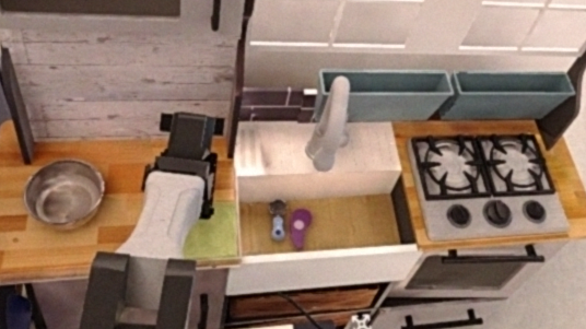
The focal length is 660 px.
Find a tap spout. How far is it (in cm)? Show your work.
Position in the image: (331, 120)
Edges: (320, 171), (343, 76)
Size in pixels = √((343 − 320)² + (171 − 76)²) = 98 px
Physical size ≈ 15.9 cm
Depth = focal length × physical size ÷ size in pixels = 660 × 15.9 ÷ 98 = 107.1 cm
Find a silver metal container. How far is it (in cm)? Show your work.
Position in the image: (66, 184)
Edges: (37, 220), (91, 166)
Size in pixels = √((91 − 37)² + (220 − 166)²) = 76 px
Physical size ≈ 11.6 cm
Depth = focal length × physical size ÷ size in pixels = 660 × 11.6 ÷ 76 = 100.7 cm
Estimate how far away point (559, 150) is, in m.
1.403
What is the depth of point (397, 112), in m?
1.252
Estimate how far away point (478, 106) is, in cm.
127.9
